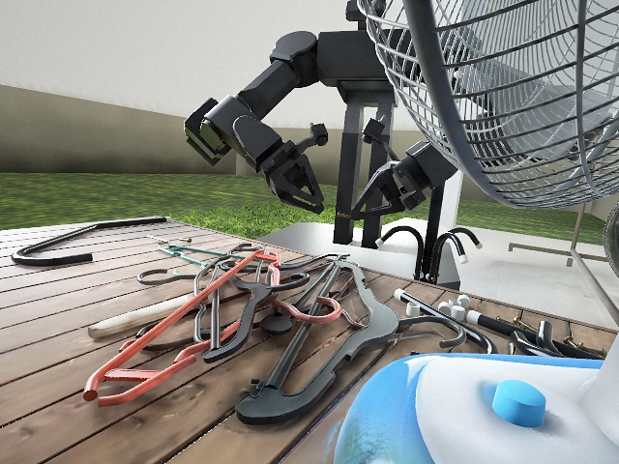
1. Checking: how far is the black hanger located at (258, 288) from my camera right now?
15.4 inches
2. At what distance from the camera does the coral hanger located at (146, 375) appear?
9.8 inches
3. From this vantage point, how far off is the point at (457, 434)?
6.1 inches
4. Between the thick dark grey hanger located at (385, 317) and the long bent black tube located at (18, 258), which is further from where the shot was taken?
the long bent black tube
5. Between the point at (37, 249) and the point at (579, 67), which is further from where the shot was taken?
the point at (37, 249)
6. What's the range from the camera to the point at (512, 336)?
14.2 inches
